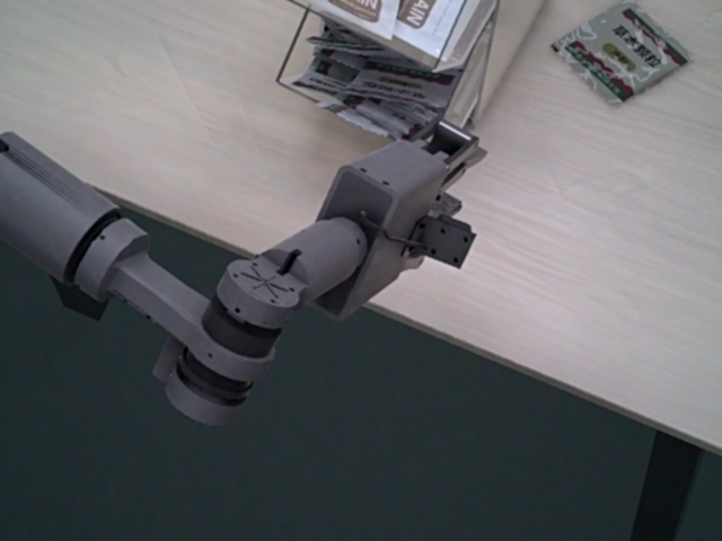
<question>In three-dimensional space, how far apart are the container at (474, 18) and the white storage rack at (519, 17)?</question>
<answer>0.4 feet.</answer>
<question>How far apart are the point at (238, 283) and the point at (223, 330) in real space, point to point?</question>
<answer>0.1 feet.</answer>
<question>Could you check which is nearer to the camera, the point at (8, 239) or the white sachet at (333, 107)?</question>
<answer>The point at (8, 239).</answer>
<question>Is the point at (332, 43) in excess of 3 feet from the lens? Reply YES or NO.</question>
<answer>YES.</answer>
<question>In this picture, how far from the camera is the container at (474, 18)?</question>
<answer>6.1 feet.</answer>
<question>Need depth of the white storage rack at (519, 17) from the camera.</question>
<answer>6.5 feet.</answer>
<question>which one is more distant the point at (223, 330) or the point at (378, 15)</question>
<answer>The point at (378, 15).</answer>
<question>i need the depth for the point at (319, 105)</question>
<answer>6.4 feet.</answer>
